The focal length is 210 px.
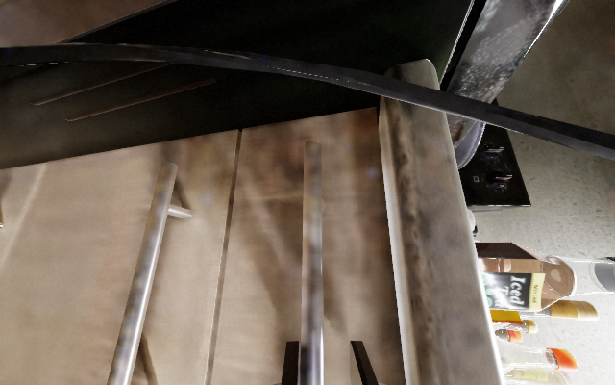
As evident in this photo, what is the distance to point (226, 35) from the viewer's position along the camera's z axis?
13.1cm

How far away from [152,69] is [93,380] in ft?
0.82

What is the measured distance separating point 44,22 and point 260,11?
134 mm

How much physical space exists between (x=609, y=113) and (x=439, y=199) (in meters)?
0.96

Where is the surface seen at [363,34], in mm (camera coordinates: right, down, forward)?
(35, -98, 129)

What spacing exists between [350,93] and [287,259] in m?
0.14

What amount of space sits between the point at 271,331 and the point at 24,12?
0.25 meters

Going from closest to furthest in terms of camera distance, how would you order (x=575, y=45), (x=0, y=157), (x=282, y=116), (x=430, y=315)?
1. (x=430, y=315)
2. (x=282, y=116)
3. (x=0, y=157)
4. (x=575, y=45)

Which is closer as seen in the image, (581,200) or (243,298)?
(243,298)

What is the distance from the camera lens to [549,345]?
497mm

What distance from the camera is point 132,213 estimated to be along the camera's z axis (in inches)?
8.37

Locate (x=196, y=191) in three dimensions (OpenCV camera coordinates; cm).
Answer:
(-10.5, -0.1, 19.9)

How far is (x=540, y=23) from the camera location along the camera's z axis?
121 millimetres

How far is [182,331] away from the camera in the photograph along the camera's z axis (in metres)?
0.16

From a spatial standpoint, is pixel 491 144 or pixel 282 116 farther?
pixel 491 144

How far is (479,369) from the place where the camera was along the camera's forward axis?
0.09 meters

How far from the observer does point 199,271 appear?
0.565 feet

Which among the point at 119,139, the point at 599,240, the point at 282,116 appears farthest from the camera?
the point at 599,240

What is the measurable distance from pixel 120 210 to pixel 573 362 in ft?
2.19

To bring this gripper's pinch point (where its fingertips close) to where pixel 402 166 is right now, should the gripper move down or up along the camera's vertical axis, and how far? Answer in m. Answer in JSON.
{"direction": "up", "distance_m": 0.107}

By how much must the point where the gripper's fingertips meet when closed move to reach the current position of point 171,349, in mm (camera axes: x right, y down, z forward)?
(-112, 28, 43)

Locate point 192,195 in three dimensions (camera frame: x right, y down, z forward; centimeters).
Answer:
(-10.9, 0.3, 19.8)

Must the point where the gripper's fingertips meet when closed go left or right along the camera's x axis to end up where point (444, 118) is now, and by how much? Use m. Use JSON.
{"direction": "right", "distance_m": 0.072}

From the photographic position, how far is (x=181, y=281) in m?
0.17

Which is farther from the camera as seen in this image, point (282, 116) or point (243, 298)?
point (282, 116)

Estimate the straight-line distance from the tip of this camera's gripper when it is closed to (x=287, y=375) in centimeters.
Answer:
3.2

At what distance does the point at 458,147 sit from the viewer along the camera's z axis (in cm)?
35.1
